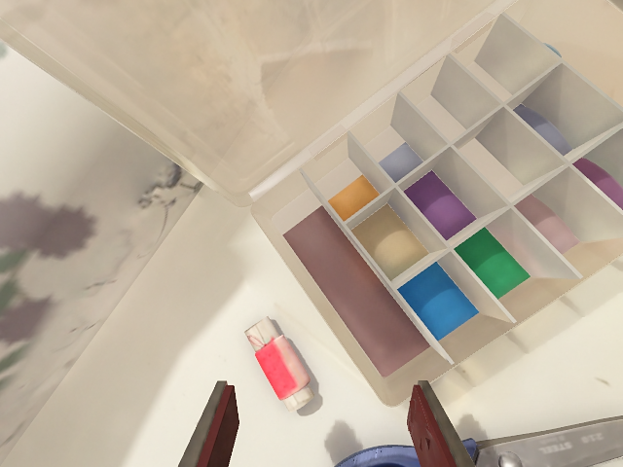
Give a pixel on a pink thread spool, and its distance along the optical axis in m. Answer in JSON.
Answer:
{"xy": [294, 398], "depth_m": 0.136}

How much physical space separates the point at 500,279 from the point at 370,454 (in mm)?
112

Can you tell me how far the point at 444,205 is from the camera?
134 millimetres

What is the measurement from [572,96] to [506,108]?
0.037 m

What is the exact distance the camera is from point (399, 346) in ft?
0.437

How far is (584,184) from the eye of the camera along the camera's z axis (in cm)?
11.0

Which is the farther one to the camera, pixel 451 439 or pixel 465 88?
pixel 465 88

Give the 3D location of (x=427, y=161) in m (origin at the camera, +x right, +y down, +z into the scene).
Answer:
(0.057, -0.036, 0.121)

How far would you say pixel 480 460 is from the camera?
117 millimetres

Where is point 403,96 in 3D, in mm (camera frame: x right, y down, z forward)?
(48, -71, 128)

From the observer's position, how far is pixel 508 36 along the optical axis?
129 mm

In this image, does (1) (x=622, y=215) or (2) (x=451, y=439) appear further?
(1) (x=622, y=215)

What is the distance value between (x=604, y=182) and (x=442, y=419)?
0.143m

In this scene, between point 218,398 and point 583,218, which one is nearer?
point 218,398

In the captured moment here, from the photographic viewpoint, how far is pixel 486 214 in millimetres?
131

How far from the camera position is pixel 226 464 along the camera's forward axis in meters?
0.082

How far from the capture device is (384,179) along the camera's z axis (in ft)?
0.418

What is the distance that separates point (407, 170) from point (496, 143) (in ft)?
0.163
